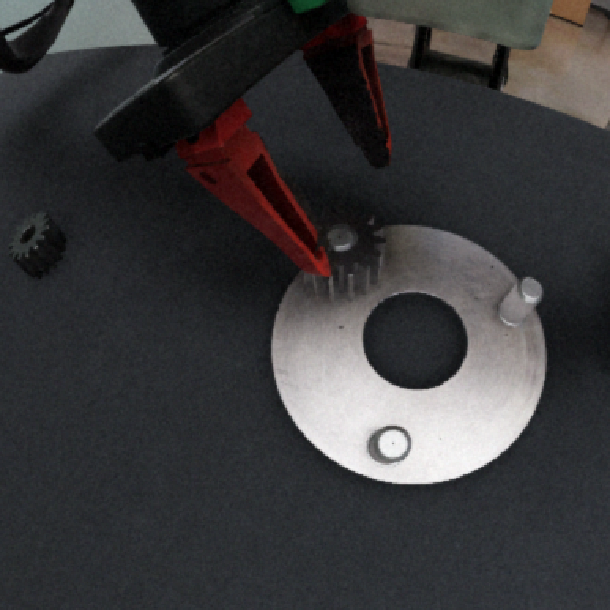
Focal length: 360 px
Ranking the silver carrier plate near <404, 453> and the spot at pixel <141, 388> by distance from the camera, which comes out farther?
spot at pixel <141, 388>
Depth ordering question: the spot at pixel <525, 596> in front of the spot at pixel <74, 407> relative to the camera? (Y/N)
Y.
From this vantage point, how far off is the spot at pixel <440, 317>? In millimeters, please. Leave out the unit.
176
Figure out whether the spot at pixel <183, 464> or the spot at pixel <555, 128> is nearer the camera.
spot at pixel <183, 464>
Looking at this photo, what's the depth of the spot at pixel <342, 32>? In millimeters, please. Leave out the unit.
107
